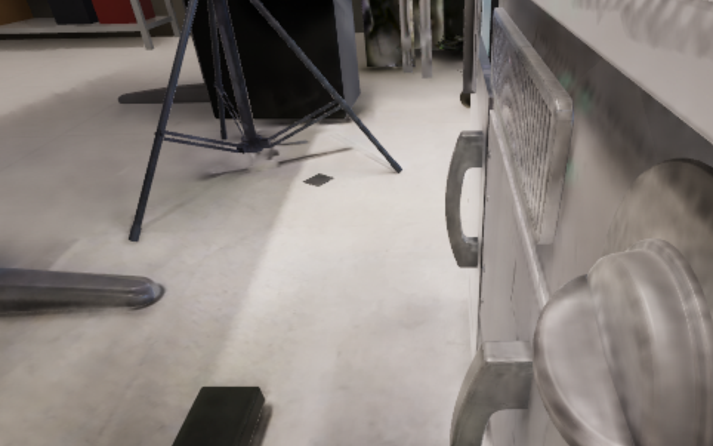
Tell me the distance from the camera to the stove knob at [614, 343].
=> approx. 5.9 centimetres
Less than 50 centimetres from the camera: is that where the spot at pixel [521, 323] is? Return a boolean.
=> true
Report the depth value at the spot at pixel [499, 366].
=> approx. 16.5 centimetres
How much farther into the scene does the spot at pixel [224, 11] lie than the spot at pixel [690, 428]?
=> approx. 98.7 centimetres
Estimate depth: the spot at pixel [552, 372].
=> approx. 6.3 centimetres
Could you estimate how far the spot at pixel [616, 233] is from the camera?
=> approx. 8.1 centimetres
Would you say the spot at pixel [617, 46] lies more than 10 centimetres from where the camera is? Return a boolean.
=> false
